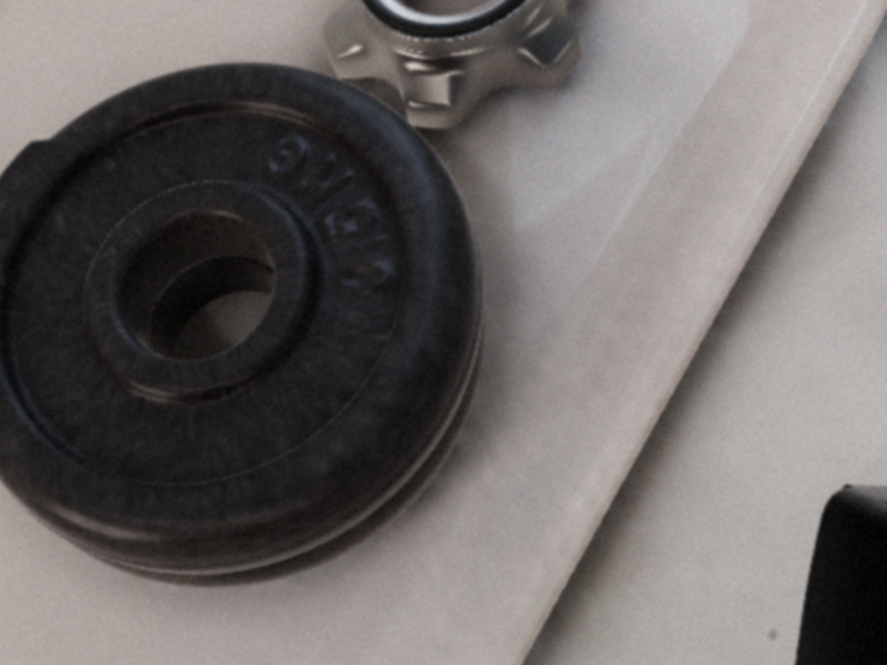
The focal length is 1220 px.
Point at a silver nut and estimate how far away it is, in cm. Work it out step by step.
Location: (463, 72)
Endpoints: (326, 49), (581, 49)
Span in pixels = 581 − 326 = 255 px
True span ≈ 4.9 cm
Distance = focal length × true span / span in pixels = 1220 × 4.9 / 255 = 23.4 cm
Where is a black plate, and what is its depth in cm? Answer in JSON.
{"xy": [336, 190], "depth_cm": 20.5}
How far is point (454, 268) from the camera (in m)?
0.194
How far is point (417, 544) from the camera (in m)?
0.213
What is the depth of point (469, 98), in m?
0.232
